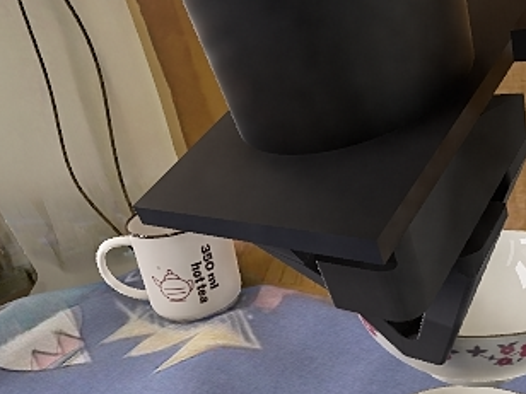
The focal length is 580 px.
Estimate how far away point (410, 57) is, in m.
0.111
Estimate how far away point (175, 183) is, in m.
0.141
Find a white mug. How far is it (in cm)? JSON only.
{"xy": [207, 278], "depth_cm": 46.2}
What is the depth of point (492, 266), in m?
0.249
